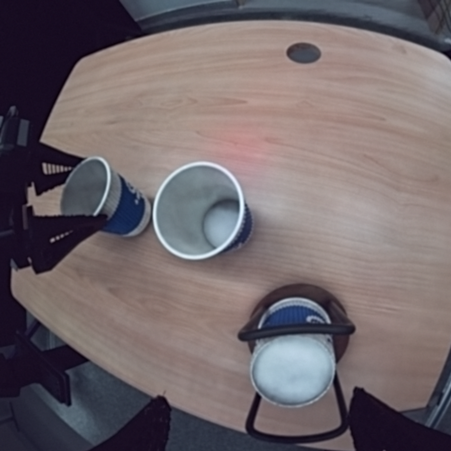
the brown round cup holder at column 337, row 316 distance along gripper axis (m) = 0.073
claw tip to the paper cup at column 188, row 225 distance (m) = 0.183
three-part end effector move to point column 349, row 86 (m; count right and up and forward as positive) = 0.133, 0.216, 0.225
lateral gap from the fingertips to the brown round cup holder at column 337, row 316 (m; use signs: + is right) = 0.061
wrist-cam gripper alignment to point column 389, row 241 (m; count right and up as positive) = 0.151, 0.030
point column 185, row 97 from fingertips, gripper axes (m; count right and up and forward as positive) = -0.085, 0.208, 0.278
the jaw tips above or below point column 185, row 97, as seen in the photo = below
